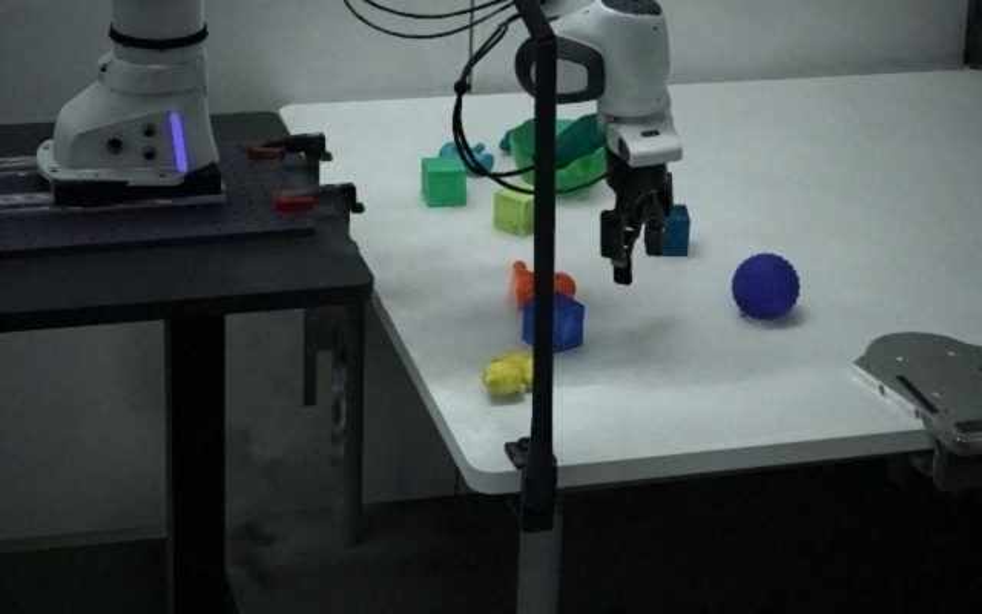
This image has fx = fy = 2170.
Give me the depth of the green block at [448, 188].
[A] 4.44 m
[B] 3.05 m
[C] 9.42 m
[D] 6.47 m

[B] 3.05 m

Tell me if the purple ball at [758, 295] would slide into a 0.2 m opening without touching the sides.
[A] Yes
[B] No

[A] Yes

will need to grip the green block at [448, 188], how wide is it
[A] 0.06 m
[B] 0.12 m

[A] 0.06 m

